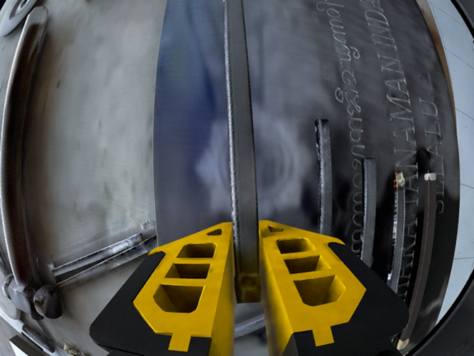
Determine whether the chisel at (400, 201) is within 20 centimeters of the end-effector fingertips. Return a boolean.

True

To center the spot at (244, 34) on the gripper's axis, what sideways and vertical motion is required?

Right 0.0 centimeters and up 8.0 centimeters

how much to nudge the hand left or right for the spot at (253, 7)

Right 0.8 centimeters

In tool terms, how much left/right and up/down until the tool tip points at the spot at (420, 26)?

Right 14.1 centimeters and up 11.7 centimeters

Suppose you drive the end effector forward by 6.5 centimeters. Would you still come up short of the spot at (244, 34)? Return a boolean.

False

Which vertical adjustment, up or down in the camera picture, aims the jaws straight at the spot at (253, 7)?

Up

